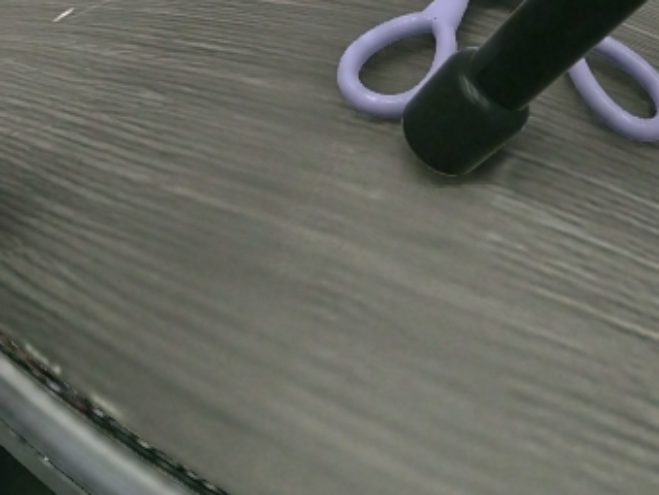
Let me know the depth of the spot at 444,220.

3.8 inches

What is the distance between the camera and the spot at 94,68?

5.3 inches

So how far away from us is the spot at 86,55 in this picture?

5.4 inches

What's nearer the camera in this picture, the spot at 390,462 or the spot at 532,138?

the spot at 390,462

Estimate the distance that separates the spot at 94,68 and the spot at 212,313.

3.6 inches

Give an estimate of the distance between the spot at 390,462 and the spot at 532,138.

2.9 inches

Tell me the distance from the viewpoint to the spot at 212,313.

3.6 inches

